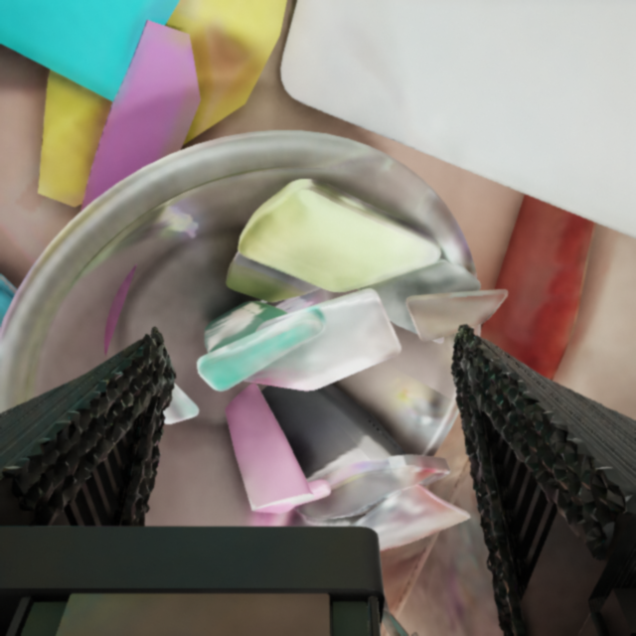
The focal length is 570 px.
Which lies at a shorter distance from the camera: the white teal slab at (286, 359) or the spot at pixel (219, 490)? Answer in a sentence.
Answer:
The white teal slab at (286, 359) is the nearer one.
Compare the depth of the spot at pixel (99, 432) and the pale yellow-green block at (316, 214). Which is farther? Tell me briefly.
Answer:
The pale yellow-green block at (316, 214), I'd say.
Can you tell how far the spot at pixel (480, 115) is from the camera? Round it. Answer in a sentence.
Answer:
The camera is 6 inches from the spot at pixel (480, 115).
